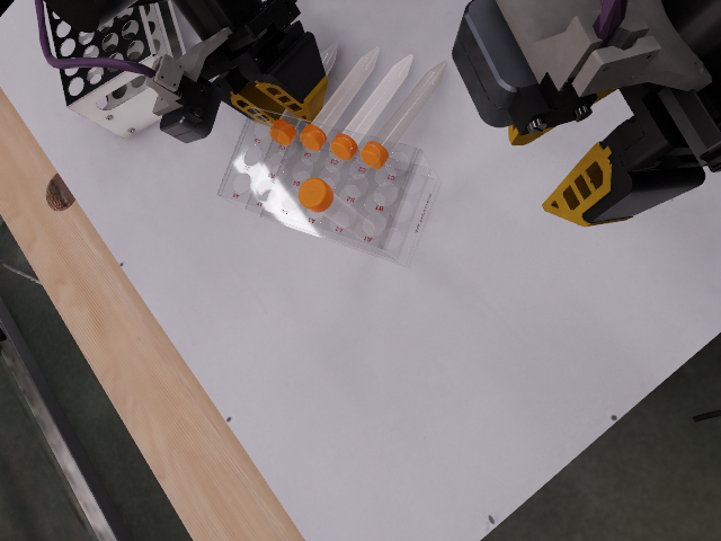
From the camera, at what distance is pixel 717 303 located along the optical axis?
368mm

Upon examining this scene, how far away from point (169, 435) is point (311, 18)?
0.426 m

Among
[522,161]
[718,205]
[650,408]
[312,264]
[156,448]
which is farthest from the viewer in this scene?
[650,408]

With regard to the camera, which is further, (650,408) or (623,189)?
(650,408)

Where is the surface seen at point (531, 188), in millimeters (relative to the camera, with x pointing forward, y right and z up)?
(425, 134, 64)

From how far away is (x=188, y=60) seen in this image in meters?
0.395

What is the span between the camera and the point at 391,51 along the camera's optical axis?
1.604ft

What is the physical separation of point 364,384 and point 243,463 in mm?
143

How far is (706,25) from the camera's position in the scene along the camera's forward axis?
0.193m

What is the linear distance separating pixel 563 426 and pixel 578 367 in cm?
4.3

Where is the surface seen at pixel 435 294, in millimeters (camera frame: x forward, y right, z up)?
(438, 61, -20)

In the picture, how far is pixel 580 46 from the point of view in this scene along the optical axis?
0.156m

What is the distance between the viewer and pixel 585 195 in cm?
25.5

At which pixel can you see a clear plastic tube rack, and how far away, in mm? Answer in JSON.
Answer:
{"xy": [404, 196], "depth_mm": 385}

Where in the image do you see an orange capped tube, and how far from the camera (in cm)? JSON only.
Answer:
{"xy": [354, 78], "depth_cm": 46.8}

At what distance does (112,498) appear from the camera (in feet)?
4.318

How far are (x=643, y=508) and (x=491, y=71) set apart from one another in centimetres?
99.8

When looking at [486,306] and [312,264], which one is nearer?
[486,306]

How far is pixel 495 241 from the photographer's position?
42.8cm
